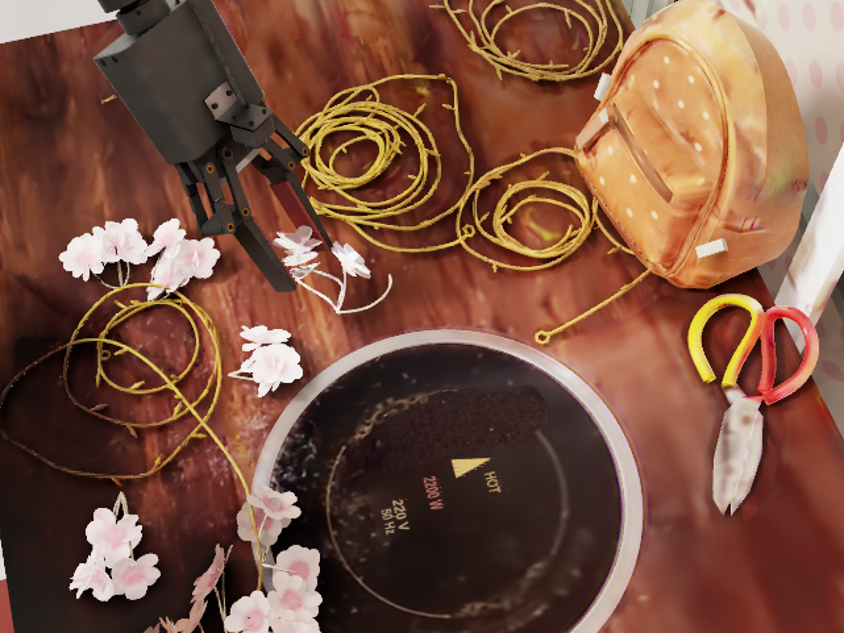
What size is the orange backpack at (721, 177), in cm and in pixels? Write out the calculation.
True size ≈ 22.6 cm
Endpoints: (628, 38), (775, 258)
Apparent size = √((775 − 628)² + (258 − 38)²) = 265 px
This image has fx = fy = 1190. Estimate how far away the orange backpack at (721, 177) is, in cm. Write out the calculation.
Distance from the camera = focal length × true size / apparent size = 1190 × 22.6 / 265 = 101.5 cm
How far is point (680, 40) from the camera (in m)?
0.94
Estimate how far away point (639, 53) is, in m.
0.99
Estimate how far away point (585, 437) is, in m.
0.99
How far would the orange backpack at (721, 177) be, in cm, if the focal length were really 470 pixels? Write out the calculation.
Distance from the camera = focal length × true size / apparent size = 470 × 22.6 / 265 = 40.1 cm
